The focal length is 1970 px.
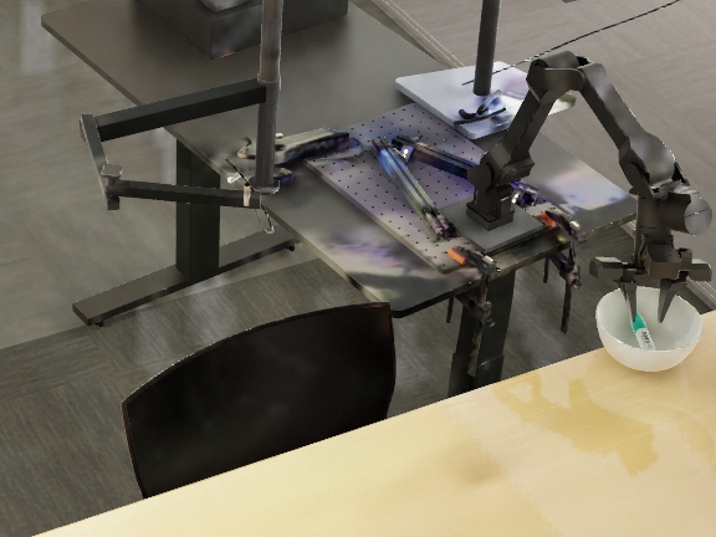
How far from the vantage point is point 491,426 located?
303.1cm

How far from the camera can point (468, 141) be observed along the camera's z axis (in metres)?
3.77

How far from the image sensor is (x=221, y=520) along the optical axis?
111.31 inches

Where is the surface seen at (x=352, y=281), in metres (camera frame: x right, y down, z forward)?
(-0.010, 0.023, 3.428)

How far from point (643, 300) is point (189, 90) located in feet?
3.62

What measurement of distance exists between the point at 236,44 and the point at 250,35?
3.5 centimetres

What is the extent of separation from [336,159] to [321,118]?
16.1 centimetres

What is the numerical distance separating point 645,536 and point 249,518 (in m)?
0.57

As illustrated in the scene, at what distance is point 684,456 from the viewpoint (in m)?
3.01

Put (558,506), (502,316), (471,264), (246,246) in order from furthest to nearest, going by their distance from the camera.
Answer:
(246,246), (502,316), (471,264), (558,506)

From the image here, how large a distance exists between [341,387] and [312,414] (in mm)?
61

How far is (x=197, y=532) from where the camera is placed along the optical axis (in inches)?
110.38

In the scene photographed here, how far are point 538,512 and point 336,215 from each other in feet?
2.86

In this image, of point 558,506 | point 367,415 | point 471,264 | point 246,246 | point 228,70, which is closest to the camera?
point 558,506

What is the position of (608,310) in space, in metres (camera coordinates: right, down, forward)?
(0.407, 0.068, 3.214)

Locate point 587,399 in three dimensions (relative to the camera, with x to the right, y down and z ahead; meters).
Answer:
(0.359, 0.206, 3.099)

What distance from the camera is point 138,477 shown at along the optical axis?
2862 mm

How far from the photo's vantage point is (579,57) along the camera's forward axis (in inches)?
128.08

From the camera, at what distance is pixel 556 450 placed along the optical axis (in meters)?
3.00

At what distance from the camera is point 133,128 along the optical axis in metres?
3.40

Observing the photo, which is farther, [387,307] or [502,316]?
[502,316]

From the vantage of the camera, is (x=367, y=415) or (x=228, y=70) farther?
(x=228, y=70)

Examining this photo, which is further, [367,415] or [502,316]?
[502,316]
